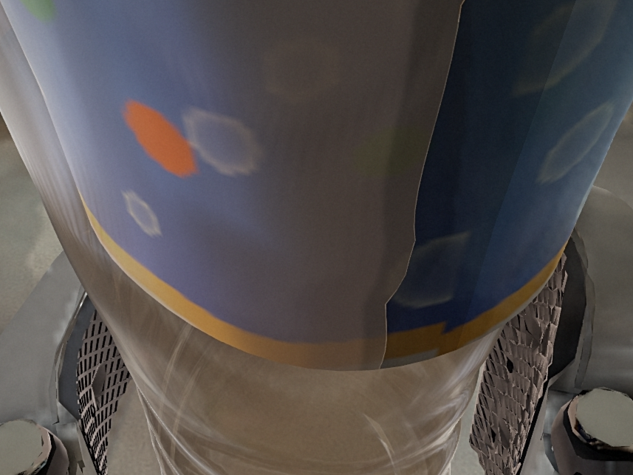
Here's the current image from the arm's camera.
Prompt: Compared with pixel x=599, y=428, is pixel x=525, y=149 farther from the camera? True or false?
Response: false

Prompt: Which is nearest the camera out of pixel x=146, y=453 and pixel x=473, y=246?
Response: pixel x=473, y=246

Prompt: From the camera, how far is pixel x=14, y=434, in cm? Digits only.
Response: 8.2

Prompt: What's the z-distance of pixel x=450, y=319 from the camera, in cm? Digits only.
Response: 6.9

